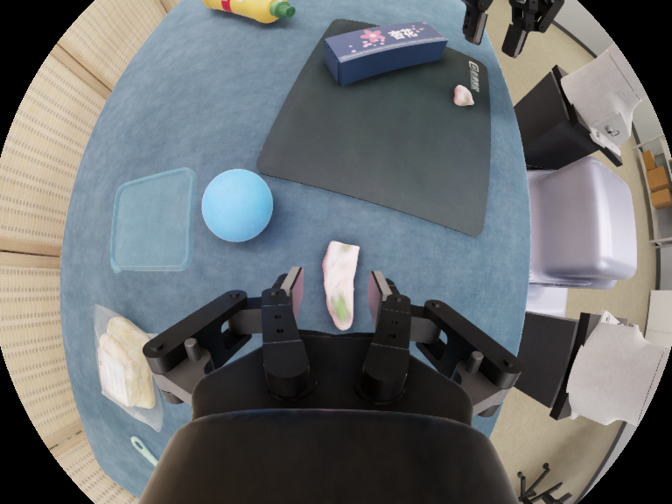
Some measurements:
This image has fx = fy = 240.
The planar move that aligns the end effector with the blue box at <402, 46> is 3 inches to the right and 9 inches up.
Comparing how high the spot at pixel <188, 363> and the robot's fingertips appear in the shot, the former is lower.
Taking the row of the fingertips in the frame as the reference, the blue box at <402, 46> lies above it.
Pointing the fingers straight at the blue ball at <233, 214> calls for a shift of 3 inches to the left and 2 inches up.
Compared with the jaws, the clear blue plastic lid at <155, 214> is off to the left.
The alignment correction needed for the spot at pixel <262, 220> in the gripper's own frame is 2 inches to the left and 1 inch up.
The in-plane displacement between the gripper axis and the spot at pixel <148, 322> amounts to 9 inches to the left and 3 inches down.
